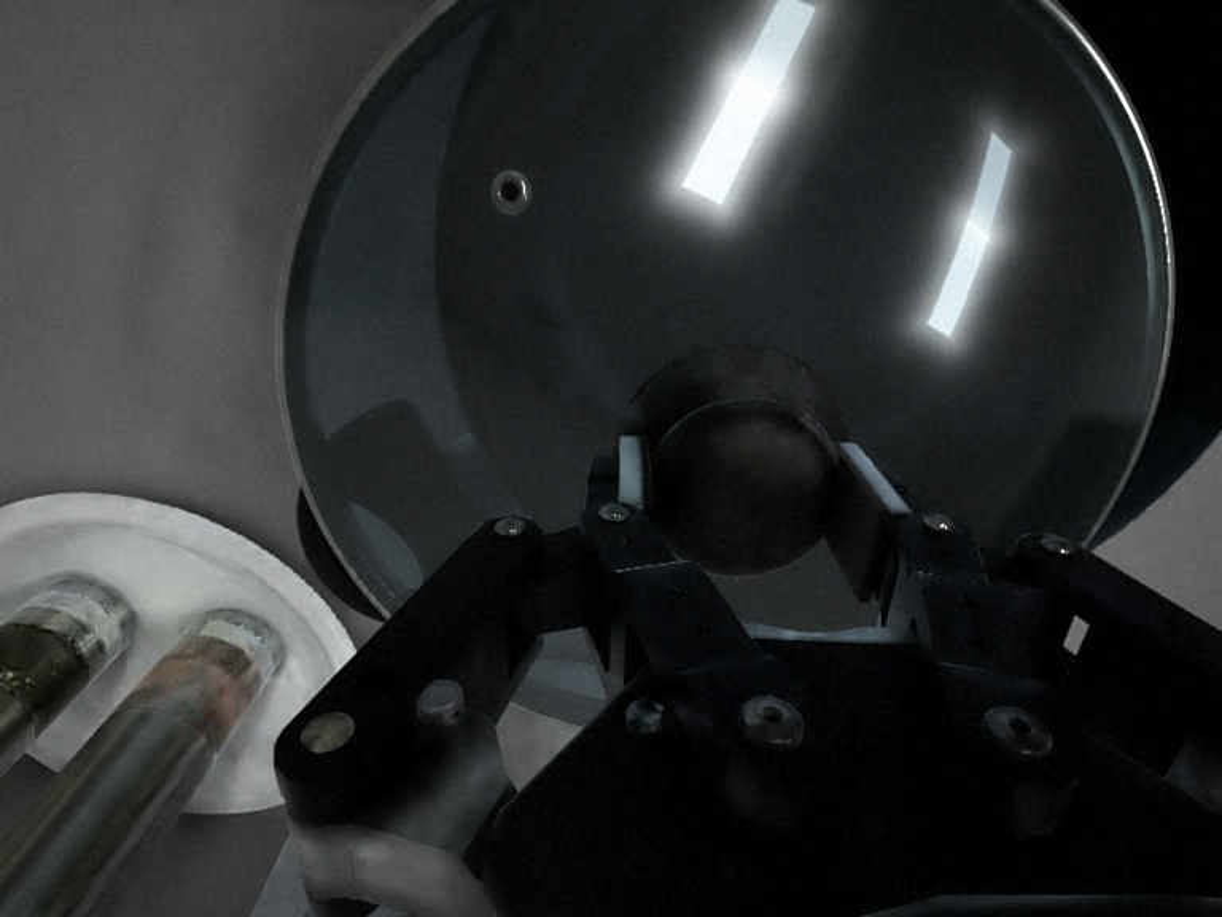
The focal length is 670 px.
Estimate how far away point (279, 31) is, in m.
0.26
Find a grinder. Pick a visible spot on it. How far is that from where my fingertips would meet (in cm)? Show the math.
Where the fingertips would meet: at (731, 470), depth ≈ 17.0 cm
Grinder: at (61, 624), depth ≈ 33.8 cm
Ahead = object depth - fingertip depth = 33.8 - 17.0 = 16.8 cm
Right of the fingertips ≈ -30.6 cm
Down from the fingertips ≈ 8.0 cm
Straight-line distance = √(ahead² + right² + down²) = √(16.8² + (-30.6)² + 8.0²) = 35.8 cm
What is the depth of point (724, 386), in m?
0.16
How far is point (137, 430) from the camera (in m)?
0.33
